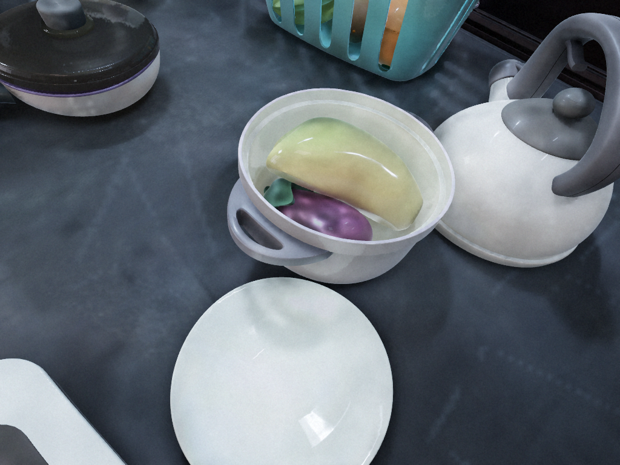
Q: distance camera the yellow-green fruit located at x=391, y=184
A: around 0.184 meters
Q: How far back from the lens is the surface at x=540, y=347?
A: around 0.200 meters
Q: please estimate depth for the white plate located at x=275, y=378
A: around 0.170 meters
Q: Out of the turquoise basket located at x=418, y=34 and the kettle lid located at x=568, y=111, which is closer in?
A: the kettle lid
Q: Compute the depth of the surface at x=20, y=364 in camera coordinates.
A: around 0.133 meters
